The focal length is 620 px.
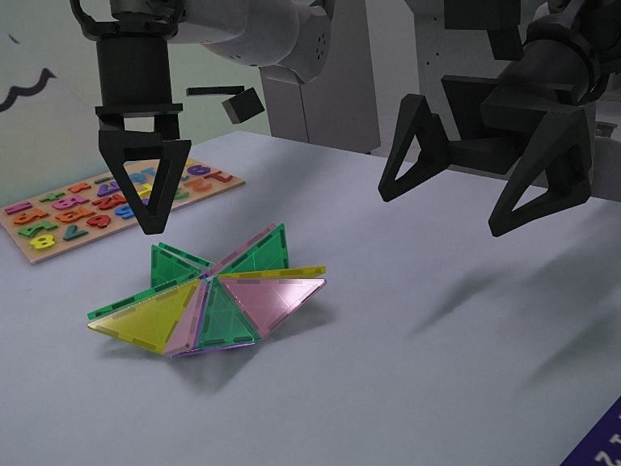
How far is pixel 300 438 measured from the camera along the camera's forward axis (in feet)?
1.33

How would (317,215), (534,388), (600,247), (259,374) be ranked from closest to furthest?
(534,388), (259,374), (600,247), (317,215)

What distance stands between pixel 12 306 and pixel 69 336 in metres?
0.11

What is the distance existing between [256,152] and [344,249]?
1.288ft

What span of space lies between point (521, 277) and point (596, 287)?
60 millimetres

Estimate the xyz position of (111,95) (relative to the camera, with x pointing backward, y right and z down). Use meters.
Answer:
(-0.500, -0.159, -0.110)

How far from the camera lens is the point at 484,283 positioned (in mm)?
540

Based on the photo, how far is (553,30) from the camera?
446mm

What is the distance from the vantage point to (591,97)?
0.49 meters

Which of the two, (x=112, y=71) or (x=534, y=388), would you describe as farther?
(x=112, y=71)

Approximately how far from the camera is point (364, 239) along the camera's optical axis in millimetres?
651

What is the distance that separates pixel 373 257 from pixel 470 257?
0.09 metres

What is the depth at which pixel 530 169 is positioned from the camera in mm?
377

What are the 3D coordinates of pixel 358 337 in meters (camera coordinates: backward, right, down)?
(-0.497, 0.038, 0.083)

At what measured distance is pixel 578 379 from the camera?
1.366 feet

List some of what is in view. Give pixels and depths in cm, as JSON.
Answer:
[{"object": "pink triangle tile", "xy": [275, 302], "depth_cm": 51.3}, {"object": "yellow triangle tile", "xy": [144, 320], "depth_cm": 52.0}, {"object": "green triangle tile", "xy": [186, 255], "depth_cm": 58.7}, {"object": "wooden number puzzle board", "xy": [101, 212], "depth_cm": 83.0}]

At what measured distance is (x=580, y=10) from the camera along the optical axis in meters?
0.46

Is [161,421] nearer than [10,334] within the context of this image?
Yes
